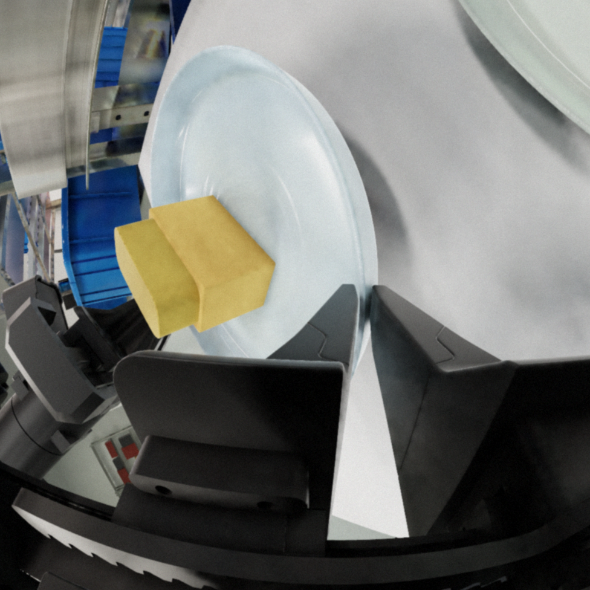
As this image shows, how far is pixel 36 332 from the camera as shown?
0.13 metres

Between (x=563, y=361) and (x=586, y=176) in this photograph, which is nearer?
(x=563, y=361)

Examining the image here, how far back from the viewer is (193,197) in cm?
20.7

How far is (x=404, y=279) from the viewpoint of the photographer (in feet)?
0.52

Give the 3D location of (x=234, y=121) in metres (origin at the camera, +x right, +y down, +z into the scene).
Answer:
(-0.030, -0.081, 0.150)

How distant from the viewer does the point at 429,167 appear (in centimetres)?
12.8

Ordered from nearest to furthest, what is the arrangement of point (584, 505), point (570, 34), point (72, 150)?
point (584, 505), point (570, 34), point (72, 150)

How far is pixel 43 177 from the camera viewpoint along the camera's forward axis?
334 millimetres

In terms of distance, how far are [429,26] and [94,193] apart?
0.71 metres

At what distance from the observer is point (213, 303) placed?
0.15 metres

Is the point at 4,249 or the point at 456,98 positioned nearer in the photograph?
the point at 456,98

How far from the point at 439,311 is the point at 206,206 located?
0.13 m

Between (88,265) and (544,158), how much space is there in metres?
0.75

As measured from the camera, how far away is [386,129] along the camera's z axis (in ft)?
0.45

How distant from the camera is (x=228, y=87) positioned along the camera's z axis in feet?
0.47

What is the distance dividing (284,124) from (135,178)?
2.257ft

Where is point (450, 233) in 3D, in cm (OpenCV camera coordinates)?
(6.4, -2.5, 13.2)
